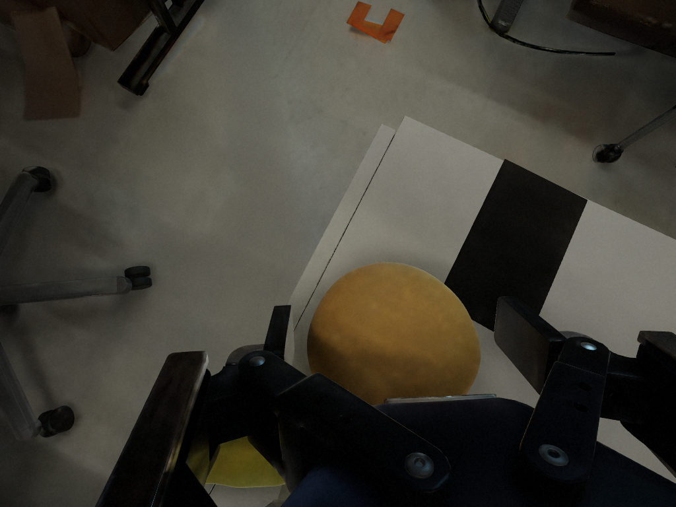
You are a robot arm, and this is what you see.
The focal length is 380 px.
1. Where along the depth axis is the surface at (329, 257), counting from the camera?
It's roughly 7.4 inches from the lens.
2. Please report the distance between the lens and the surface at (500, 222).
I'd say 7.8 inches.
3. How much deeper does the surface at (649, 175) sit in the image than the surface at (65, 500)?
About 7.9 inches.
